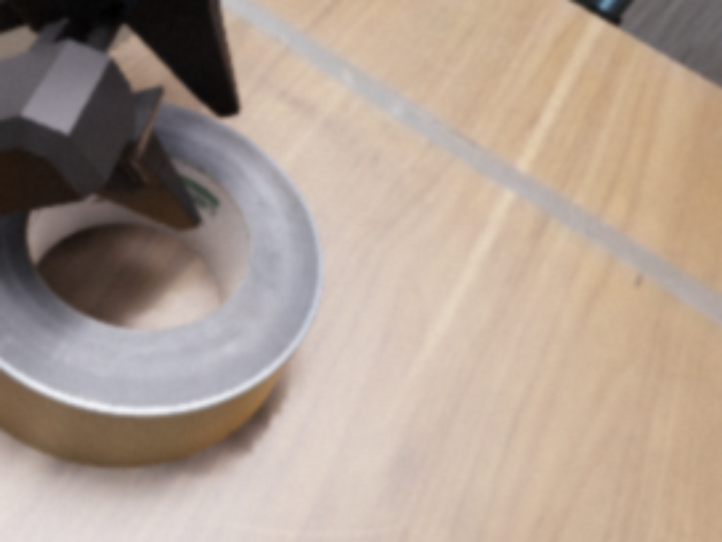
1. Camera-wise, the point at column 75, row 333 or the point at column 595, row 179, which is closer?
the point at column 75, row 333
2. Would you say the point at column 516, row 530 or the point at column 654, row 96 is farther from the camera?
the point at column 654, row 96
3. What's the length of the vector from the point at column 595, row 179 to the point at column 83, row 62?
34.4 cm
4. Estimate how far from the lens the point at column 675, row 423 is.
38.2 cm
